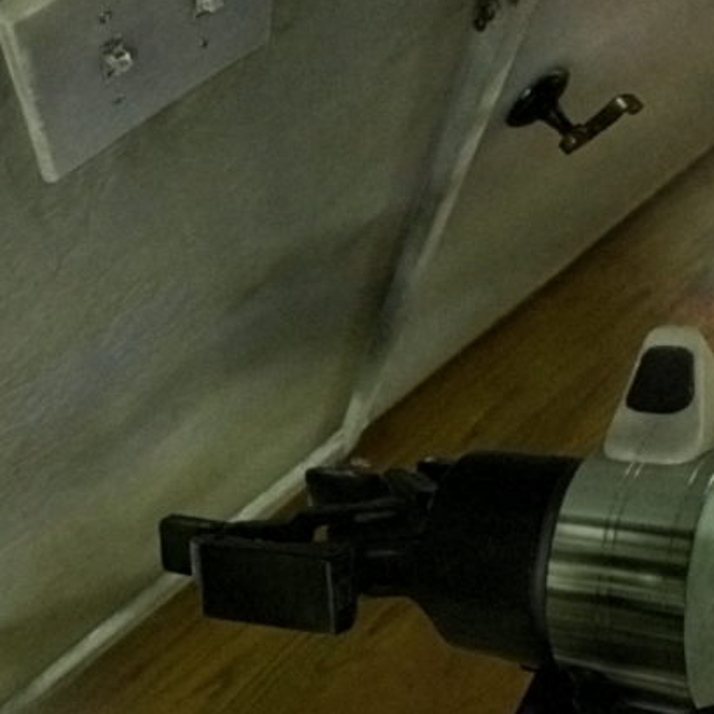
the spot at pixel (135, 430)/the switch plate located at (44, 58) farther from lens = the spot at pixel (135, 430)
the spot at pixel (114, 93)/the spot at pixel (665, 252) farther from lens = the spot at pixel (665, 252)
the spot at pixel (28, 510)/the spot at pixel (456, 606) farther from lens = the spot at pixel (28, 510)
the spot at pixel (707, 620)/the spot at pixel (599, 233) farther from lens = the spot at pixel (599, 233)
